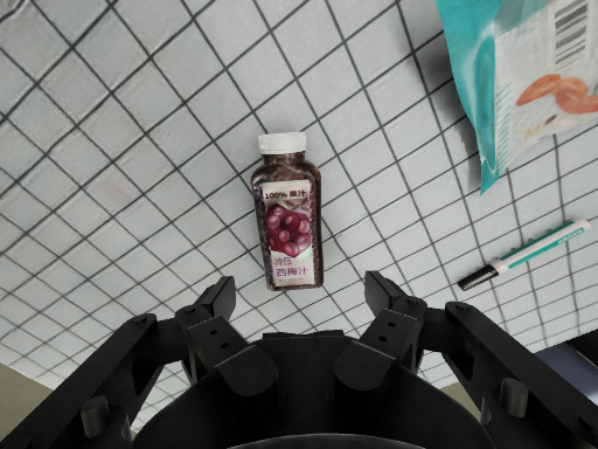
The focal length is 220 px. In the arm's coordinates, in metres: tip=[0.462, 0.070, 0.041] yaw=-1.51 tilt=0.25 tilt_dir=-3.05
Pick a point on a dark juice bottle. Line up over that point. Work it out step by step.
Dark juice bottle: at (291, 191)
Going straight down, the gripper lands at: (297, 236)
Offset right in the image: about -0.003 m
Offset up in the image: about 0.046 m
Image right, in the arm's axes = (cos(yaw), sin(yaw)) = (cos(-1.51), sin(-1.51)) = (0.061, -0.998)
Image up, in the arm's axes = (-sin(yaw), cos(yaw)) = (0.998, 0.061)
Move = offset right * image right + offset up * image up = -0.003 * (0.061, -0.998) + 0.046 * (0.998, 0.061) = (0.046, 0.006) m
Target = tip + move = (0.462, 0.070) + (0.046, 0.006) = (0.508, 0.076) m
Distance to move = sqrt(0.046^2 + 0.006^2) = 0.046 m
Already lined up (within 0.02 m)? 0.046 >= 0.02, so no
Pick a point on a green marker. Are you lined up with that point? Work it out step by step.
Green marker: at (562, 232)
Going straight down, the gripper lands at: (297, 236)
Offset right in the image: about 0.306 m
Offset up in the image: about -0.021 m
Image right, in the arm's axes = (cos(yaw), sin(yaw)) = (cos(-1.51), sin(-1.51)) = (0.061, -0.998)
Image up, in the arm's axes = (-sin(yaw), cos(yaw)) = (0.998, 0.061)
Move = offset right * image right + offset up * image up = 0.306 * (0.061, -0.998) + (-0.021) * (0.998, 0.061) = (-0.002, -0.307) m
Target = tip + move = (0.462, 0.070) + (-0.002, -0.307) = (0.460, -0.237) m
Distance to move = sqrt((-0.002)^2 + (-0.307)^2) = 0.307 m
Lined up (within 0.02 m)? 0.307 >= 0.02, so no
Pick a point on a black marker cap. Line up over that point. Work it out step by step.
Black marker cap: at (465, 282)
Going straight down, the gripper lands at: (297, 236)
Offset right in the image: about 0.213 m
Offset up in the image: about -0.089 m
Image right, in the arm's axes = (cos(yaw), sin(yaw)) = (cos(-1.51), sin(-1.51)) = (0.061, -0.998)
Image up, in the arm's axes = (-sin(yaw), cos(yaw)) = (0.998, 0.061)
Move = offset right * image right + offset up * image up = 0.213 * (0.061, -0.998) + (-0.089) * (0.998, 0.061) = (-0.076, -0.218) m
Target = tip + move = (0.462, 0.070) + (-0.076, -0.218) = (0.386, -0.148) m
Distance to move = sqrt((-0.076)^2 + (-0.218)^2) = 0.231 m
Already lined up (within 0.02 m)? 0.231 >= 0.02, so no
